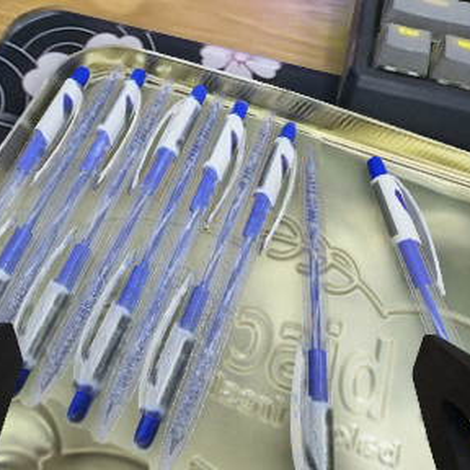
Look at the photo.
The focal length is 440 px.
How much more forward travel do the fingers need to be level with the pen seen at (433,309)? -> 4.3 cm
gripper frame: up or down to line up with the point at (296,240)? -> down
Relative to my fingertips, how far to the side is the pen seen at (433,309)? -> right: 7.5 cm
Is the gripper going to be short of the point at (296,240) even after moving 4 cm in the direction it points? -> yes
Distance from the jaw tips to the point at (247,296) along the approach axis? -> 5.1 cm
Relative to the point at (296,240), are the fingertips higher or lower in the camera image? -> lower
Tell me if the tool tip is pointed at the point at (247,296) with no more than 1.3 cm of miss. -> no
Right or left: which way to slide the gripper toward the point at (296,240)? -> right
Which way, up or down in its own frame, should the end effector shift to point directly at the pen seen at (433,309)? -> down
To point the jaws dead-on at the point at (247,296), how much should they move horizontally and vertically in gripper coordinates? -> right: 0.9 cm, down: 2.4 cm
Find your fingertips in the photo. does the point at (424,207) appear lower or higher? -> higher
